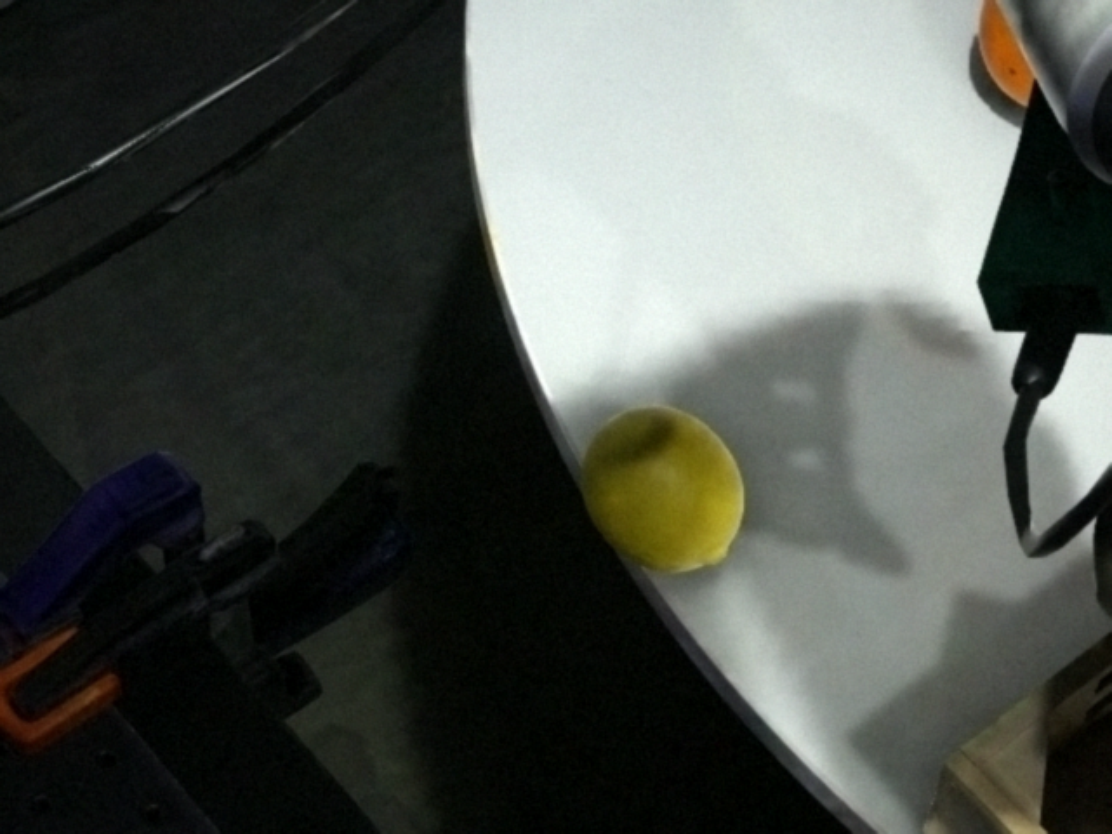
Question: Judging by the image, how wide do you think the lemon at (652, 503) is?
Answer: 5.6 centimeters

